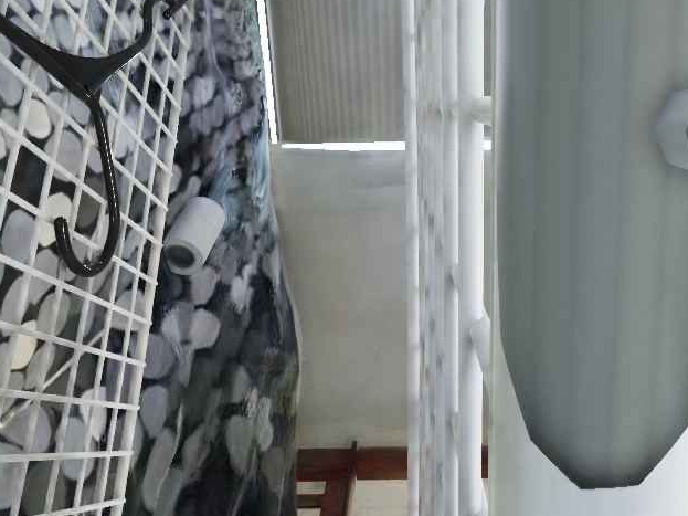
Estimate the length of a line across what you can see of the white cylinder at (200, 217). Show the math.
True span ≈ 5.9 cm
Opposite edges: (183, 208), (221, 228)
Apparent span = √((221 − 183)² + (228 − 208)²) = 43 px
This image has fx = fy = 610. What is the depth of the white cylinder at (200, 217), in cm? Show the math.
Distance from the camera = focal length × true span ÷ apparent span = 610 × 5.9 ÷ 43 = 83.7 cm
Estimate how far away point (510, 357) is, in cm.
2.1
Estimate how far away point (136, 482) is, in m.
0.64
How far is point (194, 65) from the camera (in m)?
0.86
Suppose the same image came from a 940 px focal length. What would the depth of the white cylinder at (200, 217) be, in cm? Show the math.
Distance from the camera = focal length × true span ÷ apparent span = 940 × 5.9 ÷ 43 = 129.0 cm
